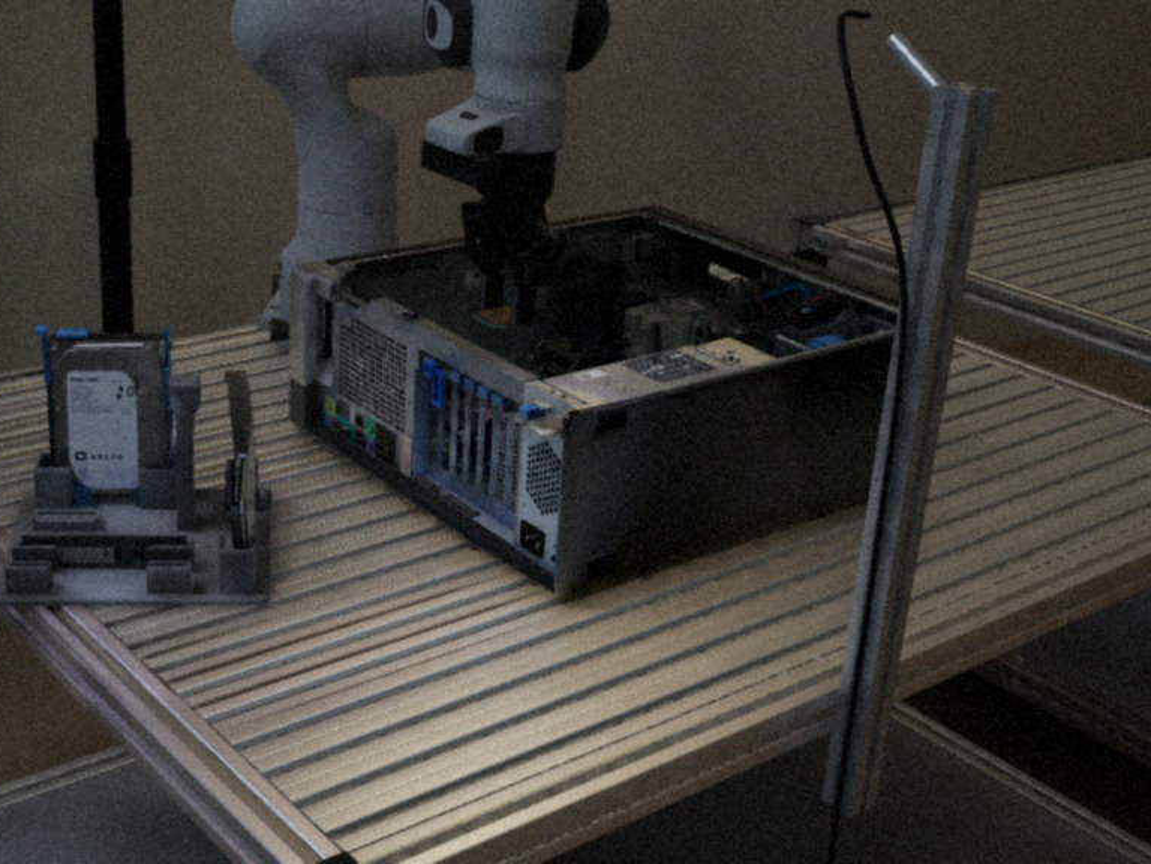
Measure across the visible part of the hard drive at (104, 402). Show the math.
Real span: about 14.7 cm
Edges: (104, 333), (106, 494)
Span in pixels = sqrt((106 - 104)^2 + (494 - 333)^2) = 161 px
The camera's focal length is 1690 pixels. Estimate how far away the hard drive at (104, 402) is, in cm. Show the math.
Distance = focal length * real span / span in pixels = 1690 * 14.7 / 161 = 154.3 cm
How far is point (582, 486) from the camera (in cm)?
134.1
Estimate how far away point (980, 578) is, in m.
1.453
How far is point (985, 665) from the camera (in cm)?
237.1
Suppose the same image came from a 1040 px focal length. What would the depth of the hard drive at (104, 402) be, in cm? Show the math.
Distance = focal length * real span / span in pixels = 1040 * 14.7 / 161 = 95.0 cm
